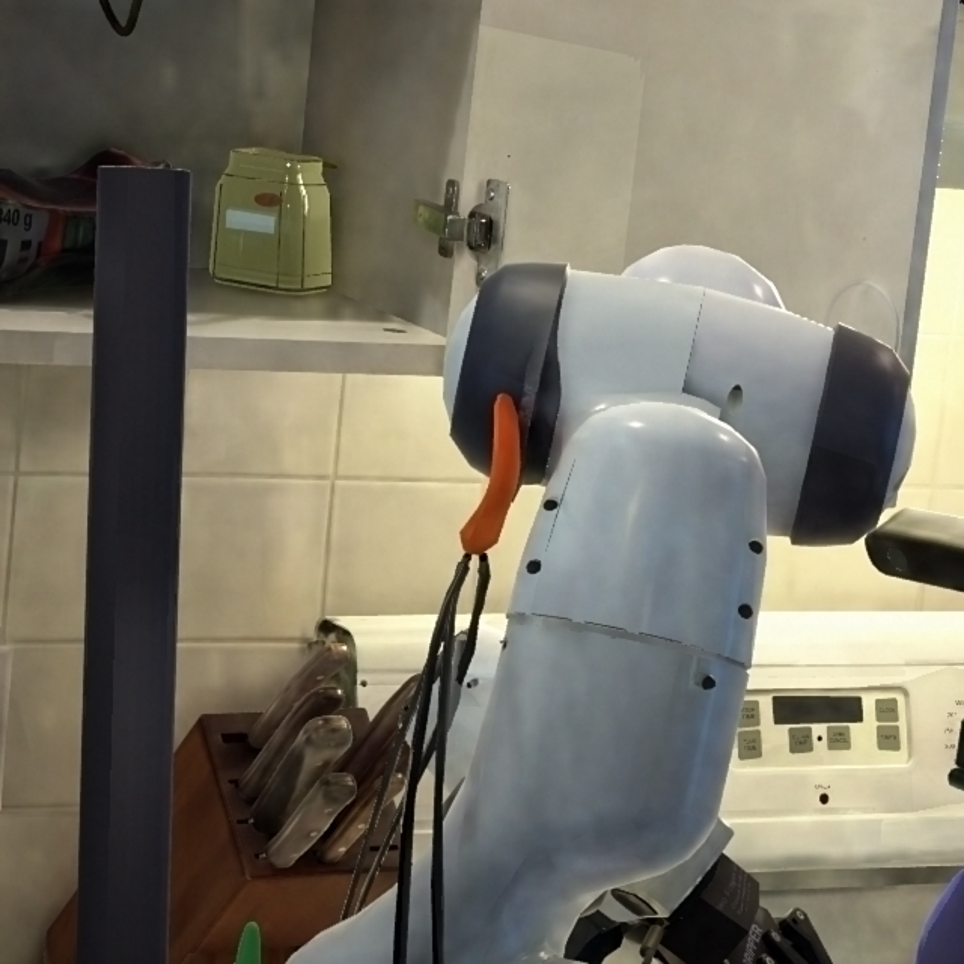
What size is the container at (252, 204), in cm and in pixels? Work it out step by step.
Actual span ≈ 7.4 cm
Edges: (214, 215), (331, 225)
Span in pixels = sqrt((331 - 214)^2 + (225 - 215)^2) = 117 px
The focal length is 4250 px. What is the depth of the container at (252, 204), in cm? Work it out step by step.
Distance from the camera = focal length * actual span / span in pixels = 4250 * 7.4 / 117 = 268.8 cm
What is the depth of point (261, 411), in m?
2.795
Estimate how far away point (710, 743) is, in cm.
183.4
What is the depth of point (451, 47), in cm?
256.2
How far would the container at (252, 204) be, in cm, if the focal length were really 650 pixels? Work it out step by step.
Distance from the camera = focal length * actual span / span in pixels = 650 * 7.4 / 117 = 41.1 cm
